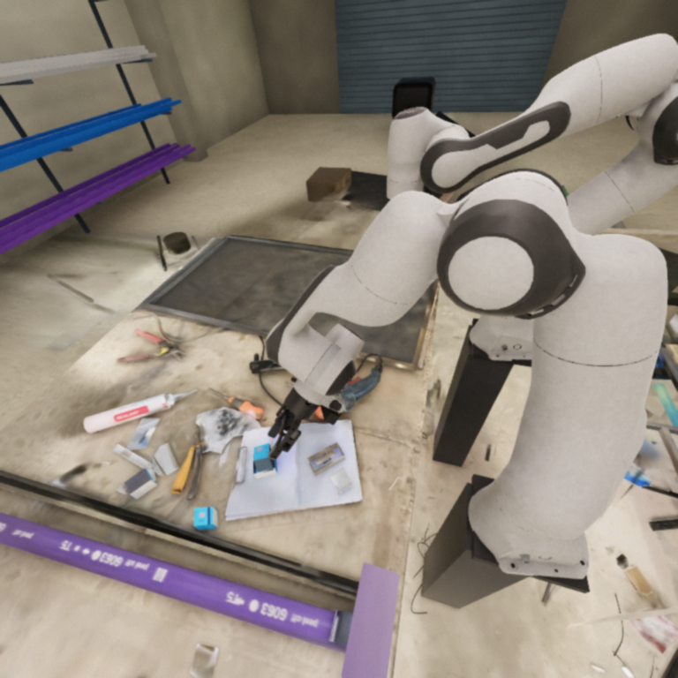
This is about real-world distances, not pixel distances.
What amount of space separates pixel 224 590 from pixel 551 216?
78.8 centimetres

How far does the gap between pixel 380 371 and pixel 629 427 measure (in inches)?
25.56

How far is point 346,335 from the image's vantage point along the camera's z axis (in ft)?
2.155

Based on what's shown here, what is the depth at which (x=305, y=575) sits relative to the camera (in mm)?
644

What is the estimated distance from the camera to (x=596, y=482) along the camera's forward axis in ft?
1.181

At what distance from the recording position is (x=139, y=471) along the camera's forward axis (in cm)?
78.8

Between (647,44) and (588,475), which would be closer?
(588,475)

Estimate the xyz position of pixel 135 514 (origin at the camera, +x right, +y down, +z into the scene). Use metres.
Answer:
(-0.472, 0.406, 0.738)

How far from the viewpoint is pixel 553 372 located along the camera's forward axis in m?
0.350

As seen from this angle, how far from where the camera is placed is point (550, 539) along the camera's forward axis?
1.866 feet

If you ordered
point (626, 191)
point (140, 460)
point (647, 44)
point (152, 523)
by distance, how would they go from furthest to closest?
point (140, 460) → point (152, 523) → point (626, 191) → point (647, 44)

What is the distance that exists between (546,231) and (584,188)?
63.0cm

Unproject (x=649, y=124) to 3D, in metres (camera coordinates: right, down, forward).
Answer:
(0.550, -0.381, 0.564)

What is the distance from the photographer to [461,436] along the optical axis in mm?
1386

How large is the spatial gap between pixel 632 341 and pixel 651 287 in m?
0.050

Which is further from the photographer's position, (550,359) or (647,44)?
(647,44)

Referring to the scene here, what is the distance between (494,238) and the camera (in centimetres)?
25.2

